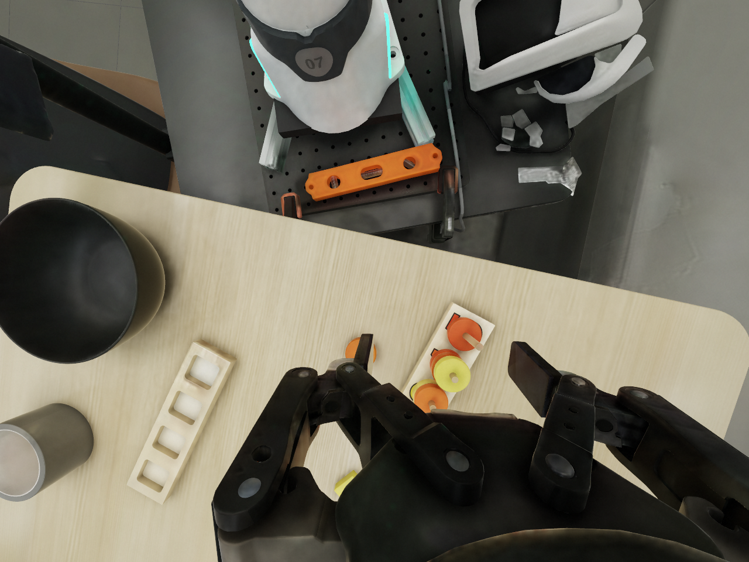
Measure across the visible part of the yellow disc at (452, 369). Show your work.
Actual size ≈ 3.7 cm
Edges: (452, 355), (452, 392)
Size in the image = 392 - 355 = 37 px
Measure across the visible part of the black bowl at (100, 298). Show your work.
Actual size ≈ 17.0 cm
Edges: (82, 203), (82, 362)
Size in the image = 362 - 203 = 159 px
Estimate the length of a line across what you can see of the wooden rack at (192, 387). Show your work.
Actual size ≈ 5.6 cm
Edges: (160, 411), (201, 431)
Size in the image = √((201 - 160)² + (431 - 411)²) = 46 px
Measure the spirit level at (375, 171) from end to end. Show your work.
Actual size ≈ 20.0 cm
Edges: (306, 189), (441, 155)
Size in the image = √((441 - 306)² + (189 - 155)²) = 139 px
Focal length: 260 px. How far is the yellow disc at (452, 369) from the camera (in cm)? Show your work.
Depth = focal length · actual size / size in the image = 260 · 3.7 / 37 = 26.0 cm
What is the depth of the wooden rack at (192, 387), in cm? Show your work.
Depth = focal length · actual size / size in the image = 260 · 5.6 / 46 = 31.7 cm
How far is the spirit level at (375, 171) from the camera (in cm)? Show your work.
Depth = focal length · actual size / size in the image = 260 · 20.0 / 139 = 37.4 cm
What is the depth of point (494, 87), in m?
0.370
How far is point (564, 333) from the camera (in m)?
0.305
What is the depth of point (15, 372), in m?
0.353
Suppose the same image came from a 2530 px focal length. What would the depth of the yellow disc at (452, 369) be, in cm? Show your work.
Depth = focal length · actual size / size in the image = 2530 · 3.7 / 37 = 253.0 cm
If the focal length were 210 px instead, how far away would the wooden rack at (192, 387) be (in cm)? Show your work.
Depth = focal length · actual size / size in the image = 210 · 5.6 / 46 = 25.6 cm
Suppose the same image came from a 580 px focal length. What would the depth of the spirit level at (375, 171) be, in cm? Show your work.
Depth = focal length · actual size / size in the image = 580 · 20.0 / 139 = 83.5 cm
